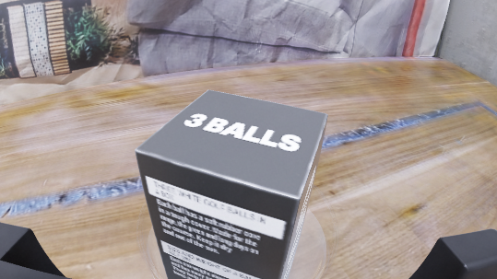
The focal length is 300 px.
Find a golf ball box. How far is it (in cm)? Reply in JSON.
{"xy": [254, 168], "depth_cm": 6.9}
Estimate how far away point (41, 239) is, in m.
0.196
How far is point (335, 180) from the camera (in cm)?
26.6
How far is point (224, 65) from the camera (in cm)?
52.5
